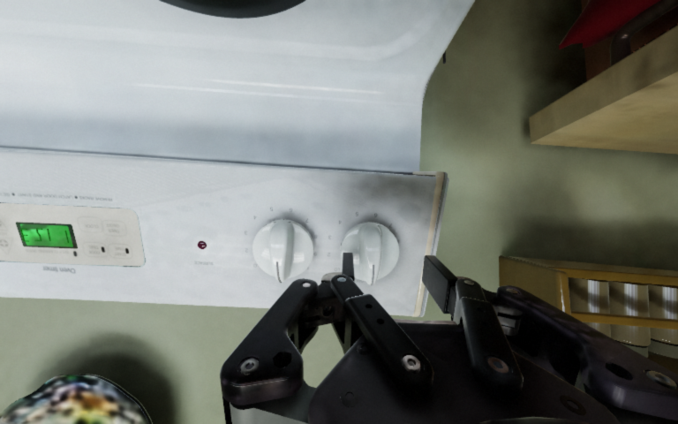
(1) distance from camera to the stove knob seen at (370,267)? Measure in mm. Answer in JSON.
Solution: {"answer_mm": 165}
(2) If I'm looking through this camera, how far away is point (418,178)? Measure in mm. Answer in JSON.
Solution: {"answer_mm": 177}
(3) Let me check the distance from the stove knob seen at (370,267) to point (26,67). Measure in mm. Answer in JSON.
Solution: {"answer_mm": 401}
(4) Compare the depth of point (586,278) and point (311,217). Which is farther? Answer in JSON.
Solution: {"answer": "point (586,278)"}
(5) Would you say point (26,67) or point (545,219) is farther from the camera? Answer in JSON.
Solution: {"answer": "point (545,219)"}
(6) Between point (509,129) and point (353,136), which is at greater depth? Answer in JSON.
Solution: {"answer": "point (509,129)"}
